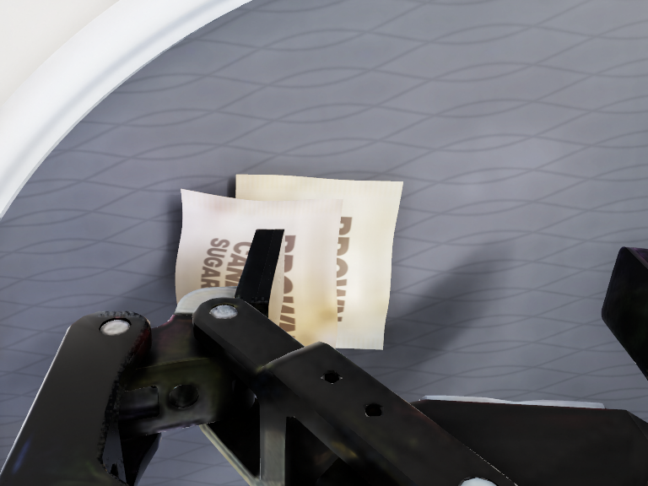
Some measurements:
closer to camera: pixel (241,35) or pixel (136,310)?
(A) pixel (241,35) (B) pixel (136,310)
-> (A)
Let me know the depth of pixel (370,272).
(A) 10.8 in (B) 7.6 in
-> (B)
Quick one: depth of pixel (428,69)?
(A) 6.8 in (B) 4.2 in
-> (A)
